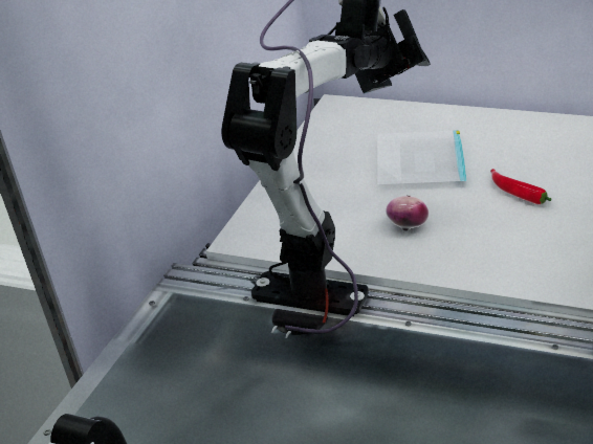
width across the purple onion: 7 centimeters
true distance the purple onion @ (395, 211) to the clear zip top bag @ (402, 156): 26 centimeters
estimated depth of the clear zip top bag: 182 centimeters
